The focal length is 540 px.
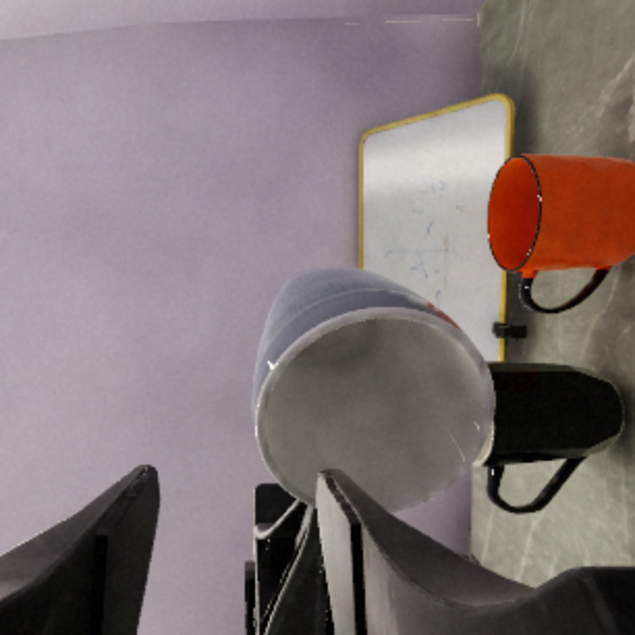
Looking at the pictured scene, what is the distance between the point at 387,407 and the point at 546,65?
1.583ft

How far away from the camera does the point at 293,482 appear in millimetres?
164

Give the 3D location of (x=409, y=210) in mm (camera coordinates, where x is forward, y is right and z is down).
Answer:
(677, 110, -130)

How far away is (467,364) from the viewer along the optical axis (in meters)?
0.166

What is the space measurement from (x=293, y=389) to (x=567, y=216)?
0.281 metres

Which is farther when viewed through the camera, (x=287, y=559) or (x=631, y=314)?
(x=631, y=314)

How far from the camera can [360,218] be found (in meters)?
0.740

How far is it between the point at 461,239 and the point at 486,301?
0.248 feet

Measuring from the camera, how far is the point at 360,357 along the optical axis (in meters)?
0.236

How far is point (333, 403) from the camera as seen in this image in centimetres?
21.8

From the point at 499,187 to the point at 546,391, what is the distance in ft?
0.563

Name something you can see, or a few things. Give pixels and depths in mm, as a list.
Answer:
- orange cup [534,210]: 488 mm
- blue-grey cup [339,360]: 238 mm

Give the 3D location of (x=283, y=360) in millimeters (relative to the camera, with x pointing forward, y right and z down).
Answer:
(146, -10, 11)

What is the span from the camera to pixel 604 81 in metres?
0.470

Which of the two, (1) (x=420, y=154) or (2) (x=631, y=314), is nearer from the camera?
(2) (x=631, y=314)

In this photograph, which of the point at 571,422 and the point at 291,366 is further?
the point at 571,422

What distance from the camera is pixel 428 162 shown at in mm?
652

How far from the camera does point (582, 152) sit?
502 mm
